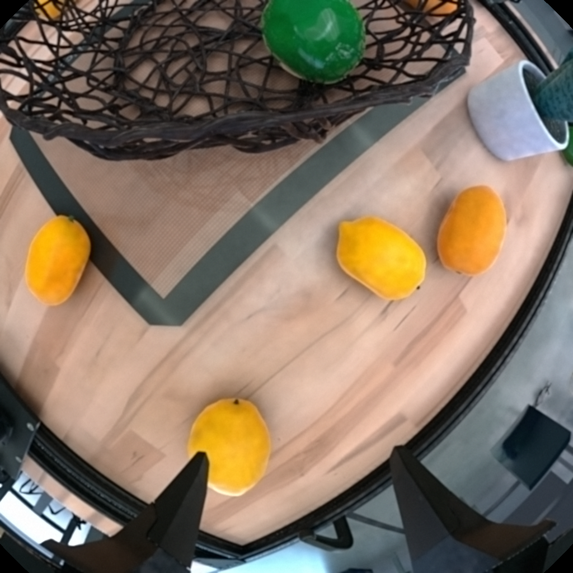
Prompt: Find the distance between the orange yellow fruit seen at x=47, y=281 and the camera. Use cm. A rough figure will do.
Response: I'd say 13 centimeters.

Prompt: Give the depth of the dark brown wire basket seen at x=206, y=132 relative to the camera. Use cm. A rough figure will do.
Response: 7 centimeters.

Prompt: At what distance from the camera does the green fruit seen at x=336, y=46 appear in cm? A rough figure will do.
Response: It's 11 centimeters away.

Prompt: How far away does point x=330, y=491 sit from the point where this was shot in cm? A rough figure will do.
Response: I'd say 24 centimeters.

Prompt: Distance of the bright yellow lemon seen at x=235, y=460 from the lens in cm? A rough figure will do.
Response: Roughly 15 centimeters.

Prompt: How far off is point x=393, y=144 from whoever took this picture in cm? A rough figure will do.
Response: Roughly 19 centimeters.

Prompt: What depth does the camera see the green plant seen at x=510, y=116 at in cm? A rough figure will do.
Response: 14 centimeters.

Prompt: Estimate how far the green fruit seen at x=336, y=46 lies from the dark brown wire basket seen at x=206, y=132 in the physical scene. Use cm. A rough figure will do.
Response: approx 11 centimeters

